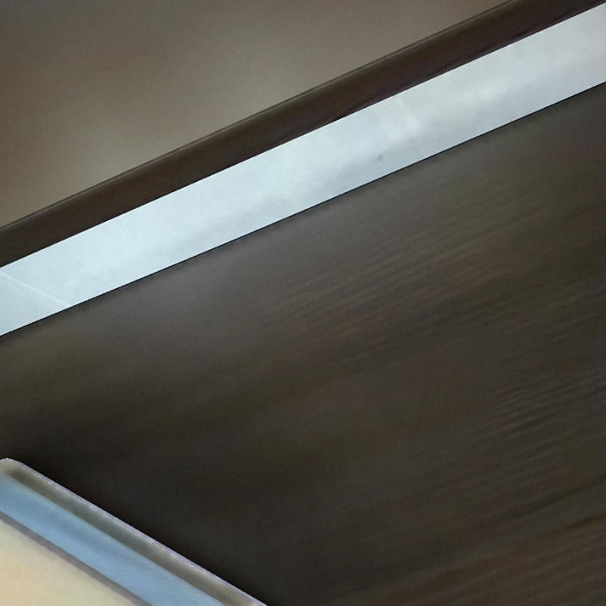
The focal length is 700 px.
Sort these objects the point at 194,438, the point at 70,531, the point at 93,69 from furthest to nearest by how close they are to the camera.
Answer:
the point at 194,438 > the point at 70,531 > the point at 93,69

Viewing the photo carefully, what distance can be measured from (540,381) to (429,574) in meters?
0.085

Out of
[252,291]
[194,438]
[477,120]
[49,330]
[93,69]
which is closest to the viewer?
[93,69]

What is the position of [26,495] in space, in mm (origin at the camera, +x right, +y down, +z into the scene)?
(-112, 78, 283)

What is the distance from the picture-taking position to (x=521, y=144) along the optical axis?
318mm

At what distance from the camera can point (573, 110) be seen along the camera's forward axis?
31.7 cm

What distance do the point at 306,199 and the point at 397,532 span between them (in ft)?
3.156

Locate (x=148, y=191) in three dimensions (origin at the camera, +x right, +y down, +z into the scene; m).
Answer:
(-0.046, -0.033, 0.208)

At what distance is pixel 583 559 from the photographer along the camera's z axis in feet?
0.807

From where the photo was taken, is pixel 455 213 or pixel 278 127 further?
pixel 455 213

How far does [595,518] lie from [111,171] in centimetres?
20.2

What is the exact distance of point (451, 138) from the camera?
116.3 cm

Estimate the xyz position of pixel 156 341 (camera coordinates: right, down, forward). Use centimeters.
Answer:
(-6.9, 1.8, 32.8)

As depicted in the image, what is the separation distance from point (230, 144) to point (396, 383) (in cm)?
13.2

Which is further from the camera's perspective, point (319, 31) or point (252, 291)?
point (252, 291)

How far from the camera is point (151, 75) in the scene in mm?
213

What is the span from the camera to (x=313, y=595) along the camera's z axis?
0.265 metres

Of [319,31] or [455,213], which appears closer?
[319,31]

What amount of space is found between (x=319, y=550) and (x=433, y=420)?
6.8cm

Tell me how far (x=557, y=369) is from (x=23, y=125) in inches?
8.32

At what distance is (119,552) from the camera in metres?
0.263

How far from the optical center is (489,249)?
30.2cm

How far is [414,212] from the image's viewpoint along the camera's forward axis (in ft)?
1.045
